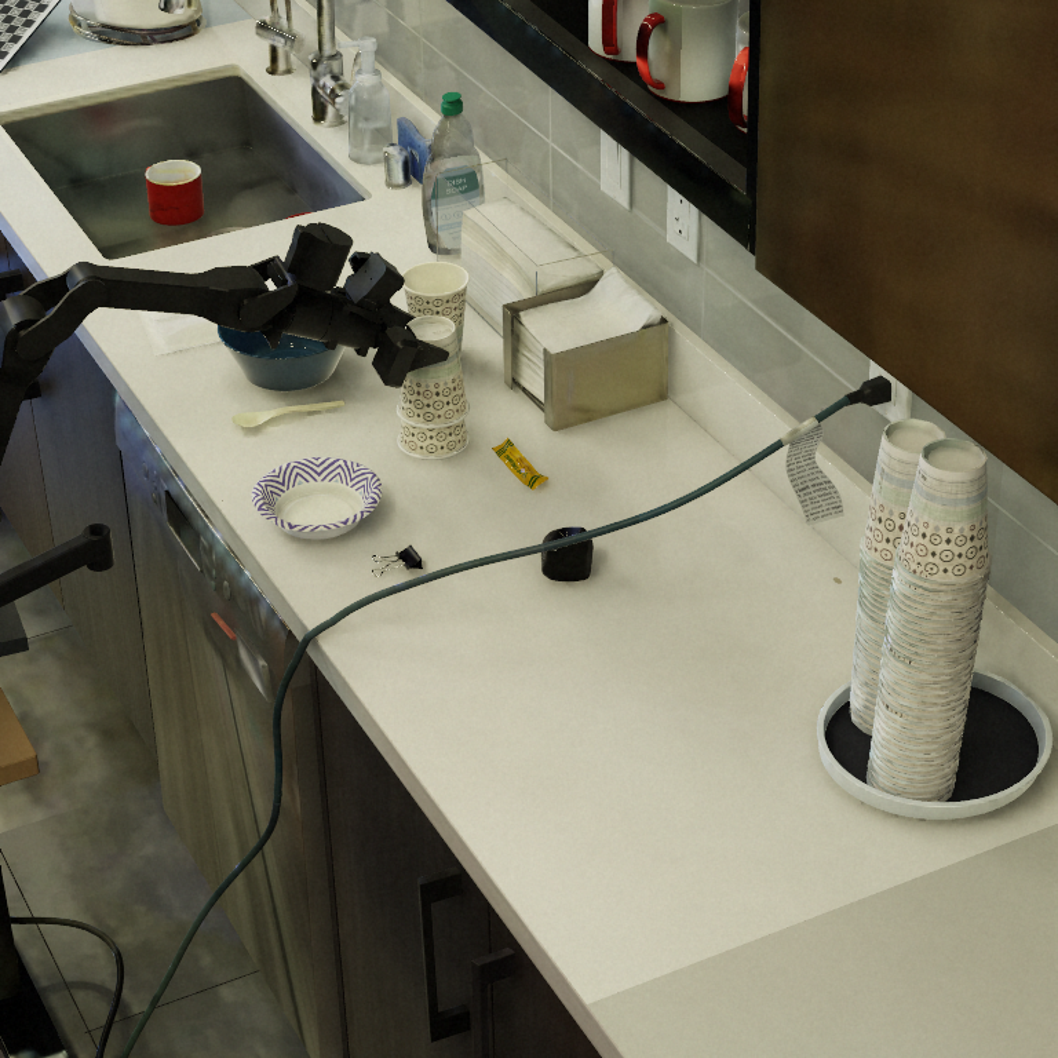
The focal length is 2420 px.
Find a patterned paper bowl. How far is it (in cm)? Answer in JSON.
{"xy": [287, 498], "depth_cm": 285.6}
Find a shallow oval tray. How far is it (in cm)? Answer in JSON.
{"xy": [989, 730], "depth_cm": 245.3}
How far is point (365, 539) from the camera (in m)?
2.793
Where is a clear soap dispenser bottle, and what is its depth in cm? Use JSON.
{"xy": [365, 119], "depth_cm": 357.6}
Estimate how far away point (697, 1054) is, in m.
2.119
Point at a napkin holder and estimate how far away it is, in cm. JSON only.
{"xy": [635, 382], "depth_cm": 299.8}
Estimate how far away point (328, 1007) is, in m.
3.064
